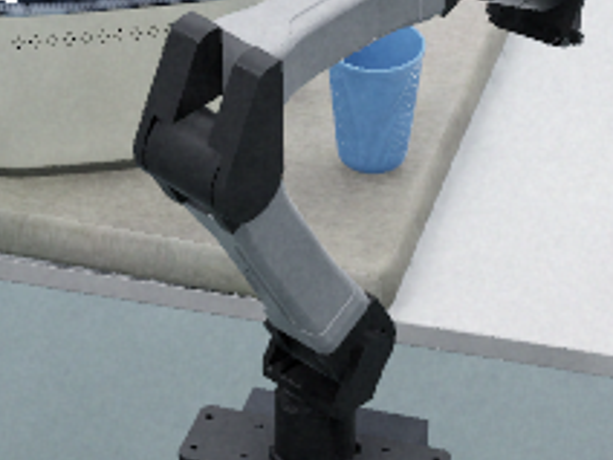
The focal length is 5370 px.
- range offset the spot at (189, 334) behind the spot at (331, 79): 1.2 meters
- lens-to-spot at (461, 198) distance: 4.4 meters
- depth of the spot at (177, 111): 3.8 meters
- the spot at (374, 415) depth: 4.1 meters
